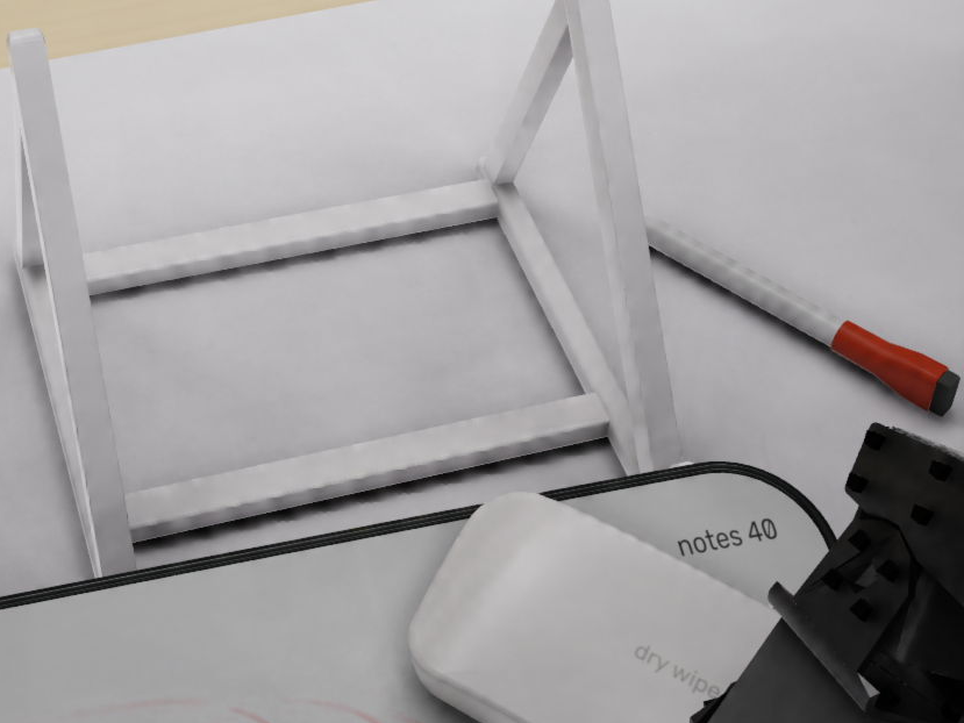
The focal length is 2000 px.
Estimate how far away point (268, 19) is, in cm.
83.8
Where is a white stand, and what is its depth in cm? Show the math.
Pixel: (530, 429)
Opposite edges: (27, 309), (640, 199)
Span in pixels = sqrt((640 - 27)**2 + (309 - 199)**2) = 623 px
Real span ~ 20.9 cm
Depth = focal length * real span / span in pixels = 2000 * 20.9 / 623 = 67.1 cm
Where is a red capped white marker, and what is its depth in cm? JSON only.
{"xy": [666, 236], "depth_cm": 70.5}
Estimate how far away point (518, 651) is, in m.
0.48
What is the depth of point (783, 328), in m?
0.69
